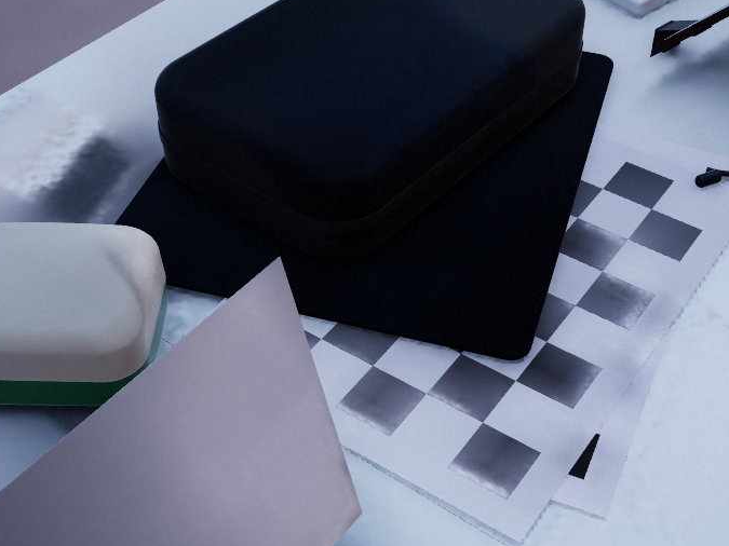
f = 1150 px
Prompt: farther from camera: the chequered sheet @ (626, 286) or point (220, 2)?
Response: point (220, 2)

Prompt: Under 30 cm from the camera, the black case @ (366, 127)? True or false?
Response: false

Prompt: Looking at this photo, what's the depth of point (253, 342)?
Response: 47.3 cm

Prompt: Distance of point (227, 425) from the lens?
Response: 45.7 cm

